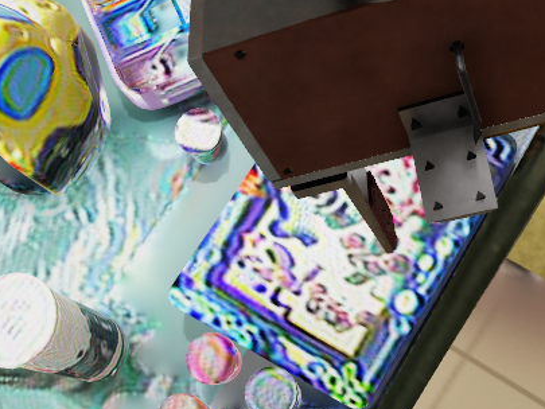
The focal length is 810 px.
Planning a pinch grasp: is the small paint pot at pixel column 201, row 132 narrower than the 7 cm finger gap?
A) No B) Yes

B)

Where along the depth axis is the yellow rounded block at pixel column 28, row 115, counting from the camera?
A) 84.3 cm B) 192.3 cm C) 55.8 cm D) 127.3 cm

C)

